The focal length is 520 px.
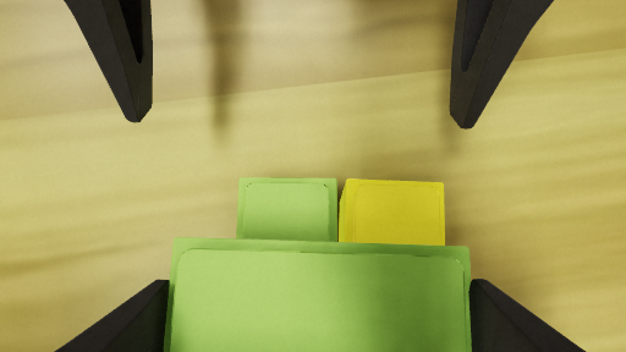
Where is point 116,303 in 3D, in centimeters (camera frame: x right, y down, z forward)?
(-7.3, 4.8, 19.6)

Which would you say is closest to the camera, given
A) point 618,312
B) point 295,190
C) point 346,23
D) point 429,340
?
point 429,340

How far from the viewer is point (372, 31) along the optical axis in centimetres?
22.3

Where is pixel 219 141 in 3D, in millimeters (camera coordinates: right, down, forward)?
(-38, -14, 211)

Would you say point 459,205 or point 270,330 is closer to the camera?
point 270,330

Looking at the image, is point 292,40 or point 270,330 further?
point 292,40

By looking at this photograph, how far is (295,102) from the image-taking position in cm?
21.5

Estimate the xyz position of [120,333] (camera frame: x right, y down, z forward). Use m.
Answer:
(-0.031, 0.025, 0.085)

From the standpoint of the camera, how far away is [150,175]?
0.681ft

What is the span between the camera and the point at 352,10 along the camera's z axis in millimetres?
225

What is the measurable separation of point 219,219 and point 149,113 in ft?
0.175

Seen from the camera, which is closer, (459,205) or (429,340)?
(429,340)

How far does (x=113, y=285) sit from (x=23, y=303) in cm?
3.3

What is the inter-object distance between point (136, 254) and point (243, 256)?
0.357ft

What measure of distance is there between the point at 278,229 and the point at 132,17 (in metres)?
0.072

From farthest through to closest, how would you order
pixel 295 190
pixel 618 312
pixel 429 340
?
pixel 618 312 > pixel 295 190 > pixel 429 340

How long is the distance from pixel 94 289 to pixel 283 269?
121 millimetres

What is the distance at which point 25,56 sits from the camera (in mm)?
219

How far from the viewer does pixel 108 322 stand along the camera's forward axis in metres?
0.089

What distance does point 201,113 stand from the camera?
8.41 inches

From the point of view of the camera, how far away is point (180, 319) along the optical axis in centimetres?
10.4

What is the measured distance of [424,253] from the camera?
0.111m

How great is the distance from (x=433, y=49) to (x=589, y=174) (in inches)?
3.20
